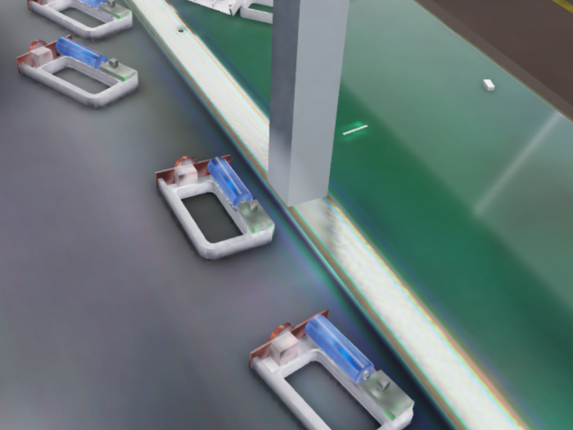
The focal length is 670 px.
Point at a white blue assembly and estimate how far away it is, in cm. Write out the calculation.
Position in the image: (242, 207)
Endpoints: (182, 226), (245, 186)
Apparent size = √((245 - 182)² + (226 - 186)²) = 75 px
Real size ≈ 6.1 cm
Depth = focal length × real size / apparent size = 670 × 6.1 / 75 = 54.5 cm
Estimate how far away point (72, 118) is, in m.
0.608
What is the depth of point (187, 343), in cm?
45.2
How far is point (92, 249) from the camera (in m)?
0.500
